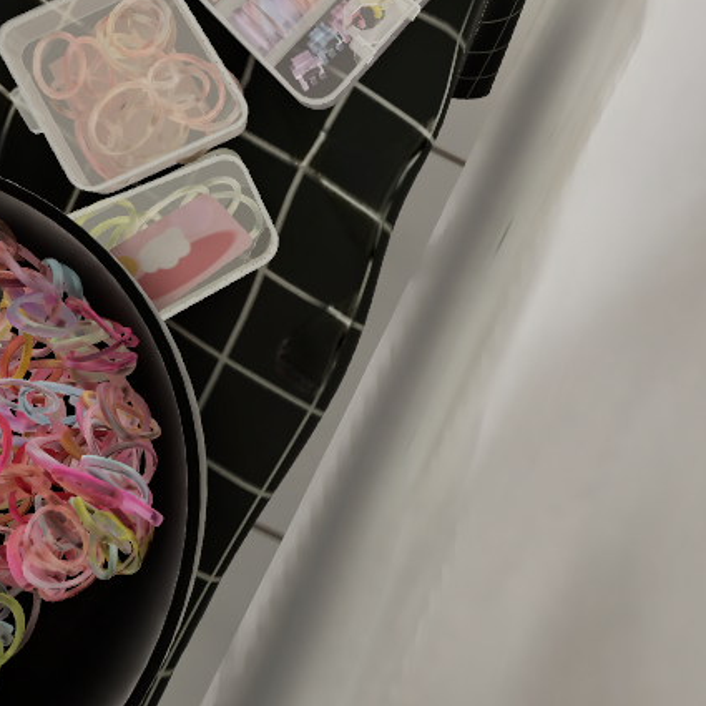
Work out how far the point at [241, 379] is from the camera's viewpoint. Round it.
28 cm
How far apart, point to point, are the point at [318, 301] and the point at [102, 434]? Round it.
8 cm
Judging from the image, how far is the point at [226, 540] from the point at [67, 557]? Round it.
5 cm
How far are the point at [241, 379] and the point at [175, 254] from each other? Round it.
5 cm
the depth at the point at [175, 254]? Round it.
26 cm
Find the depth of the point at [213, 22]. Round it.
28 cm
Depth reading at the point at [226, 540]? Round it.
29 cm
